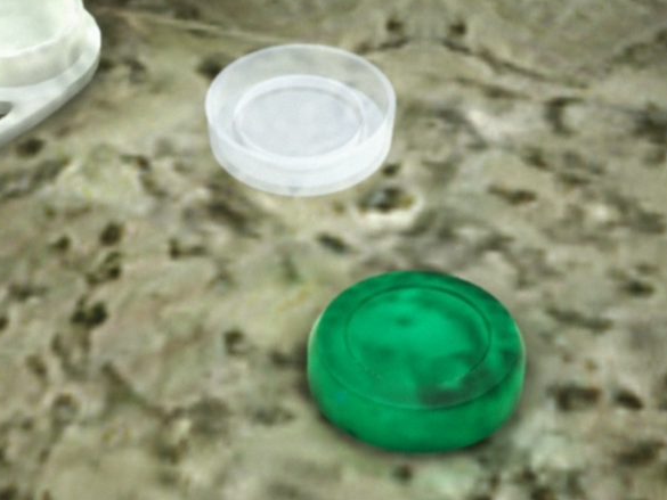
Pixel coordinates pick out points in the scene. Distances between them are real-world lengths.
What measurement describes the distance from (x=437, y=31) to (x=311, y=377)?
0.09 m

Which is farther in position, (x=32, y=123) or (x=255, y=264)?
(x=32, y=123)

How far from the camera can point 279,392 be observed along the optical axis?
0.33 metres

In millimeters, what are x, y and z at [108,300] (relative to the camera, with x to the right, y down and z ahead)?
(-36, 8, 341)

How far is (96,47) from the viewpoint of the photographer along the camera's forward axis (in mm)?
383

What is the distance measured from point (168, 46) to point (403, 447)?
105 millimetres

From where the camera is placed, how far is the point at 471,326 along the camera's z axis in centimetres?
32.5

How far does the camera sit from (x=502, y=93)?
380mm

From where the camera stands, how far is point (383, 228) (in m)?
0.35

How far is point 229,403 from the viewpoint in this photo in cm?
32.5

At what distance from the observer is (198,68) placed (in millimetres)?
384

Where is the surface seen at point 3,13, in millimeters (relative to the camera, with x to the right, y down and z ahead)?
(-60, -43, 388)

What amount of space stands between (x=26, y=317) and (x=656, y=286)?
101mm

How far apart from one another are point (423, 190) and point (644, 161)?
3.9 cm

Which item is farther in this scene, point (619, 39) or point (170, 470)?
point (619, 39)

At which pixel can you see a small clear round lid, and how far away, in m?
[261,141], 0.367 m

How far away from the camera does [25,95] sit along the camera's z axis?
37.2 cm
